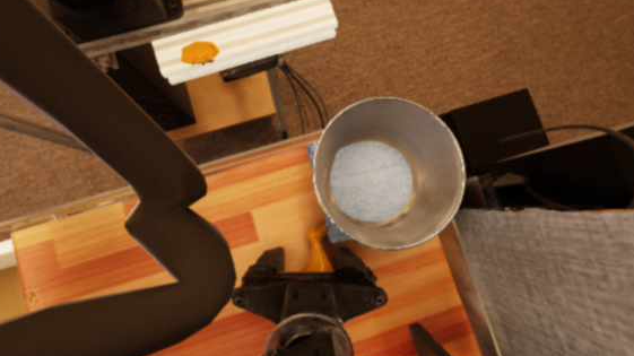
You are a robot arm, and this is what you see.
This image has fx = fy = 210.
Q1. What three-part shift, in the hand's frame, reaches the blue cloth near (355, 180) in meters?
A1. right 0.044 meters, up 0.074 meters, forward 0.007 meters

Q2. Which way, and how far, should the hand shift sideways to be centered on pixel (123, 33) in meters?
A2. left 0.196 meters

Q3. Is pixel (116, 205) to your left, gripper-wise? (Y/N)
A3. Y

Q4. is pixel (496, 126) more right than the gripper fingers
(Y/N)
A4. Y

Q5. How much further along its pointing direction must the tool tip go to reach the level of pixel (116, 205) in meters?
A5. 0.006 meters

